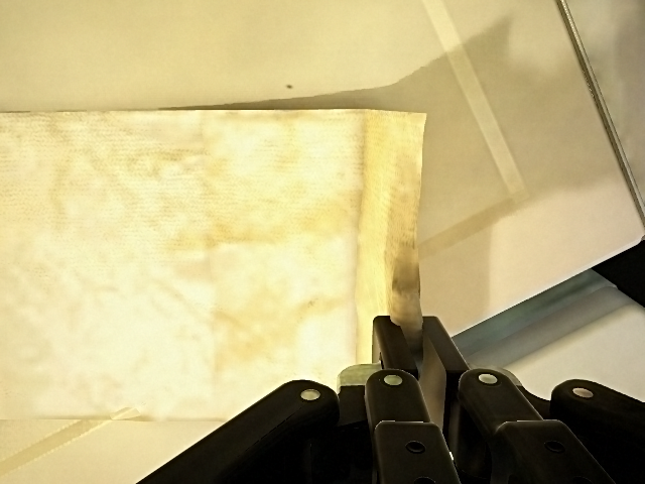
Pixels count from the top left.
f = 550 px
What depth does the camera see the point at (313, 174) at?
1) 47 centimeters
2) 23 centimeters
3) 16 centimeters
4) 33 centimeters
Answer:
2
If I'm looking through this camera, how far away is the point at (291, 253)?
1) 13 centimeters
2) 4 centimeters
3) 24 centimeters
4) 7 centimeters
Answer:
3
Can you see whether the point at (160, 387) or the point at (86, 18) is farther from the camera?
1) the point at (86, 18)
2) the point at (160, 387)
Answer:
2
Would the point at (414, 317) be farther from the viewpoint than the point at (432, 142)?
1) No
2) Yes
Answer:
1
